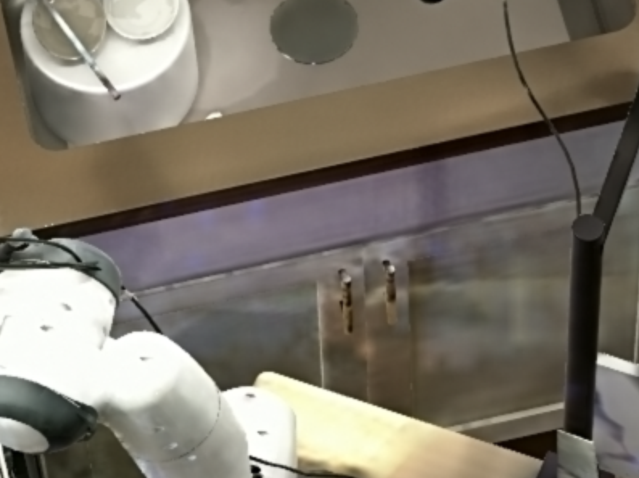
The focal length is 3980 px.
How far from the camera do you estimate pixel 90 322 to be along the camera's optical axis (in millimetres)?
3845

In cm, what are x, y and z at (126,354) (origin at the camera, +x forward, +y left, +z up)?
(385.1, 18.7, -11.2)

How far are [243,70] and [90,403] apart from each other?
42.74 inches

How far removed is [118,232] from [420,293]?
1.537ft

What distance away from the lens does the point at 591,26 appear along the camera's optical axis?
4853mm

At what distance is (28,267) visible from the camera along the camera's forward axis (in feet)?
12.547

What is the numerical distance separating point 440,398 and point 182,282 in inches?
21.40

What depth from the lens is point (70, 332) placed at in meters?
3.825

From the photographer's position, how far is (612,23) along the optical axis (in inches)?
189.08

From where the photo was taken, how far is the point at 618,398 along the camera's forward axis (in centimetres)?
436.0

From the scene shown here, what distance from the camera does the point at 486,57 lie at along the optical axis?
4.844 meters

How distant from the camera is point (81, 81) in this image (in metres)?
4.688

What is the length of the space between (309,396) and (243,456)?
0.619 metres

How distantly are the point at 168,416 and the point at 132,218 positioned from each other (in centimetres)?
69.3

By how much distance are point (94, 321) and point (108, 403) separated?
0.081 m

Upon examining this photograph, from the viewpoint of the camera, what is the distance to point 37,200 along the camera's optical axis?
4.508 m

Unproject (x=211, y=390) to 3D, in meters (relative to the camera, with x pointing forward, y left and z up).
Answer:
(3.906, 0.106, -0.149)

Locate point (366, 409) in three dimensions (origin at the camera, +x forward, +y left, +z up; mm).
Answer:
(4575, -54, -196)
